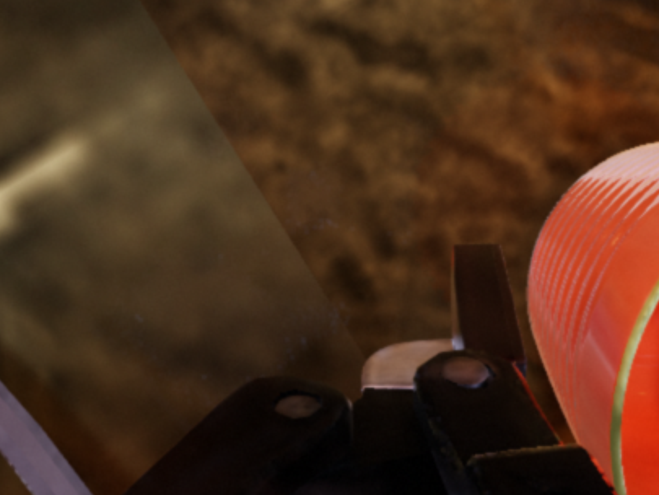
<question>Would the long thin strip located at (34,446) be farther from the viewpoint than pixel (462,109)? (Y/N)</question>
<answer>N.</answer>
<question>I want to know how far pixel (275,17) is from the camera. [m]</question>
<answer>0.217</answer>
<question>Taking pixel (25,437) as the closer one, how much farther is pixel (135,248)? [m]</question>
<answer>0.033</answer>
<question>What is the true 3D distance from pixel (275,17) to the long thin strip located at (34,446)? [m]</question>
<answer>0.089</answer>
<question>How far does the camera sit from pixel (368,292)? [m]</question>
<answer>0.229</answer>
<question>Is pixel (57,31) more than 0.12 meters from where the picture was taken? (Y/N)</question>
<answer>Y.</answer>
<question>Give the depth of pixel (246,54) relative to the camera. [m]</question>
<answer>0.218</answer>
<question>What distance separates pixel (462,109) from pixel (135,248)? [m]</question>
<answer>0.069</answer>
